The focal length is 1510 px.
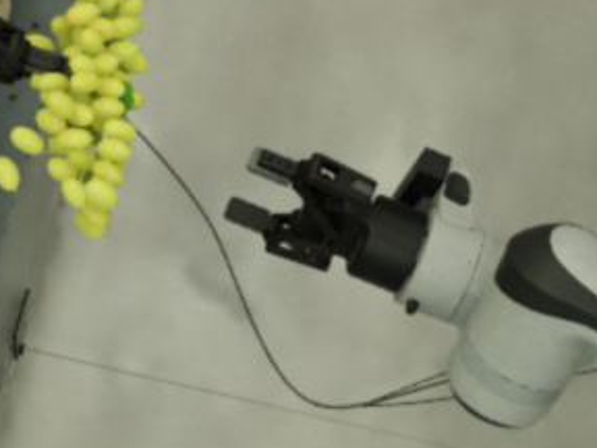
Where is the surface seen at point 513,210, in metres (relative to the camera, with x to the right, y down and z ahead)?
(0.332, -0.021, 2.323)

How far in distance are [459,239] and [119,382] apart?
3.249 feet

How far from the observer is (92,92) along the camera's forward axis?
128.6 centimetres

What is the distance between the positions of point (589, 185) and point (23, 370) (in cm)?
91.3

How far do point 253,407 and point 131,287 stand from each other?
25.1cm

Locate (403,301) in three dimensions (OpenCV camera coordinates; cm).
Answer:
(8.9, 6.6, 127.8)

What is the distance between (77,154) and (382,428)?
1032mm

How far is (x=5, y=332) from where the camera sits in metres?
1.902

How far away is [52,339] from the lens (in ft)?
7.078

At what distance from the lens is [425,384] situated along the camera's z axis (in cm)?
220.2

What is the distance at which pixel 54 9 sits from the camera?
1819 millimetres

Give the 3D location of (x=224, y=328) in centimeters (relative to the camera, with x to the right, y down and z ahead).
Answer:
(-10.7, 15.3, 219.5)

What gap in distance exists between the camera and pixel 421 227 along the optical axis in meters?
1.265

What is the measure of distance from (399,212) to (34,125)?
0.639 metres

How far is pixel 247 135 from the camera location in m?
2.313

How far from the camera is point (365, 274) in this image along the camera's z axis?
1271 millimetres

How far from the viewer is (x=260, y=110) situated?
7.647 feet

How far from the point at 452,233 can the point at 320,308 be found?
3.196 ft
